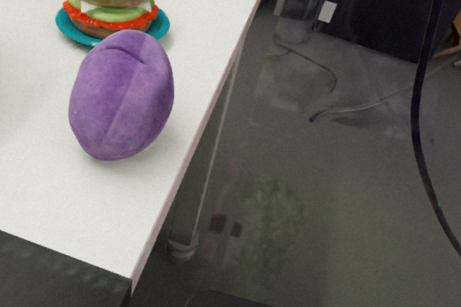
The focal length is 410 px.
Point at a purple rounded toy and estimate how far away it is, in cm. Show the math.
Location: (126, 62)
Edge pixels: (101, 160), (144, 32)
Size in the image = √((144 - 101)² + (160 - 32)²) = 135 px
Physical size ≈ 8.2 cm
Distance from the camera = focal length × physical size / size in the image = 410 × 8.2 / 135 = 24.9 cm
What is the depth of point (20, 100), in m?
0.296
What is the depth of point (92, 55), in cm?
24.8
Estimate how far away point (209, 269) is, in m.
1.102
